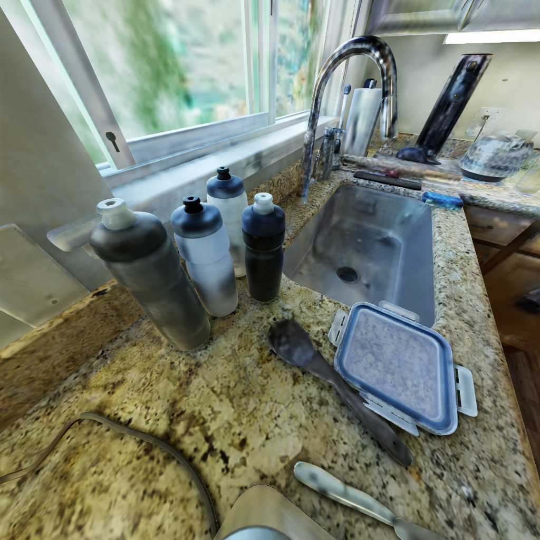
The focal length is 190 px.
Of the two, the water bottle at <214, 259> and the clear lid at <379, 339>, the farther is the clear lid.
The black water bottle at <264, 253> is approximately 6.4 centimetres in width.
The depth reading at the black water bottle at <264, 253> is 30.4 centimetres.
